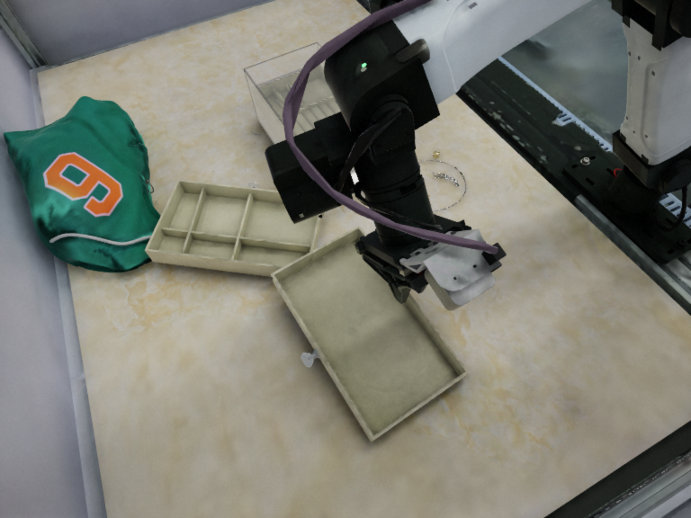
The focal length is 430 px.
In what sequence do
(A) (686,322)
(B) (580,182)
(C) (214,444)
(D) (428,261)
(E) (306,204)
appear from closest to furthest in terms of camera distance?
(D) (428,261), (E) (306,204), (C) (214,444), (A) (686,322), (B) (580,182)

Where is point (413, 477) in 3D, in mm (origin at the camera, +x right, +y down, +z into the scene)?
(72, 232, 462)

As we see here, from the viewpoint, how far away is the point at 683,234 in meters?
0.593

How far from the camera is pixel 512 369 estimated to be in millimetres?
519

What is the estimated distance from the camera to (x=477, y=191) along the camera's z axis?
2.205ft

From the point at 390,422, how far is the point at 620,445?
246 mm

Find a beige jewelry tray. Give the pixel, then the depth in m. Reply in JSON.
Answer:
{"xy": [352, 313], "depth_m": 0.546}

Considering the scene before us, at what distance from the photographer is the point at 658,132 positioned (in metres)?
0.463

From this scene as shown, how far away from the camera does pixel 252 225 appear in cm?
64.8

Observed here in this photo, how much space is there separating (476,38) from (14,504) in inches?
20.83

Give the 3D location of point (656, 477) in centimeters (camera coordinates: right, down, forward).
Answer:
(34.9, 24.5, 48.8)

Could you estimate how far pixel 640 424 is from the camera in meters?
0.477

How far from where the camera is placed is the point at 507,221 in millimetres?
637

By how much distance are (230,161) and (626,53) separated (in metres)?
0.842

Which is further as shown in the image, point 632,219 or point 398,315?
point 632,219

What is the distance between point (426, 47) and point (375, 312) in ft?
1.096

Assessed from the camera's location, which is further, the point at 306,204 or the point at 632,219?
the point at 632,219

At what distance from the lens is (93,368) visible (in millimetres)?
550
